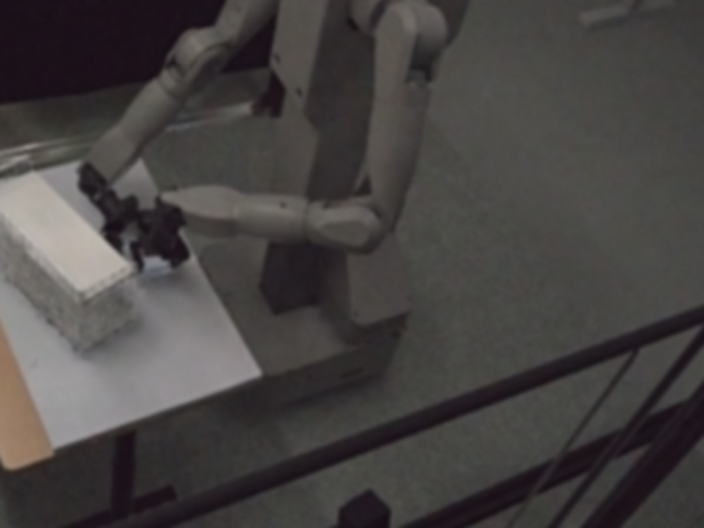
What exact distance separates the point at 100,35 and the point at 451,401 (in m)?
2.486

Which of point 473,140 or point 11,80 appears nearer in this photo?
point 11,80

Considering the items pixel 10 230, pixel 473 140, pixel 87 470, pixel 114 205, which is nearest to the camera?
pixel 10 230

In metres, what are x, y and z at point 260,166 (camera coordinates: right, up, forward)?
(-0.338, 0.359, 3.720)

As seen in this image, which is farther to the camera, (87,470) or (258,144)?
(258,144)

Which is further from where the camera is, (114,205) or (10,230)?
(114,205)

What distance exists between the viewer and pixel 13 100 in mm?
3305

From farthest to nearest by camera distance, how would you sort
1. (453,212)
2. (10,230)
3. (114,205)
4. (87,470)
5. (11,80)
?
(453,212) > (11,80) > (87,470) > (114,205) > (10,230)

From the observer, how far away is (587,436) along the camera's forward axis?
127.80 inches

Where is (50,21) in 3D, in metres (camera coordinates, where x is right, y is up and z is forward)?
(-0.950, 0.764, 3.160)

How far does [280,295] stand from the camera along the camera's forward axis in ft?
9.566

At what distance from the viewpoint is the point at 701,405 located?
2.099 metres

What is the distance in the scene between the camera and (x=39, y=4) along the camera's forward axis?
311.3cm

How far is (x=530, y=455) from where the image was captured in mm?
3159

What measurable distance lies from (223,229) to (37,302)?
50.2 cm

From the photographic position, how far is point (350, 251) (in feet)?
7.190

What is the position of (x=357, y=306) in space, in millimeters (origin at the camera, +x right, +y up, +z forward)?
(15, -120, 2891)

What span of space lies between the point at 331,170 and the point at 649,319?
1628mm

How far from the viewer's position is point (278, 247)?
2821mm

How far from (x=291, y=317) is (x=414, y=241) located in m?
0.794

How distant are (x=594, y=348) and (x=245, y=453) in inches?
73.61

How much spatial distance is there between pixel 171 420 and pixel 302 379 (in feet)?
1.335

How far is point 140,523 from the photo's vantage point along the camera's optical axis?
99.5cm
